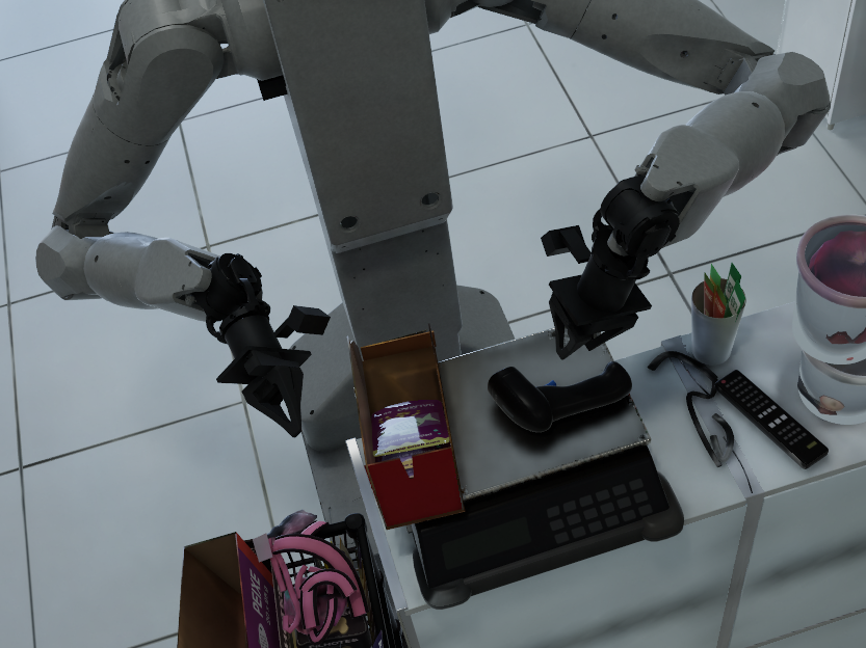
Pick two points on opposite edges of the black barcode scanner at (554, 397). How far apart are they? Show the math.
Physical size ~ 17.4 cm
Edges: (495, 400), (628, 394)
Apparent size = sqrt((628 - 495)**2 + (400 - 394)**2) = 133 px
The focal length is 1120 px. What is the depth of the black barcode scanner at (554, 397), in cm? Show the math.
Distance = focal length * physical size / apparent size = 1120 * 17.4 / 133 = 146.5 cm
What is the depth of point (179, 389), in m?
2.846
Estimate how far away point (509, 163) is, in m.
3.192
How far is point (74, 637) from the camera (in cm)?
247.4
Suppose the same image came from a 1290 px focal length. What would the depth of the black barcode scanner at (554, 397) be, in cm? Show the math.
Distance = focal length * physical size / apparent size = 1290 * 17.4 / 133 = 168.8 cm
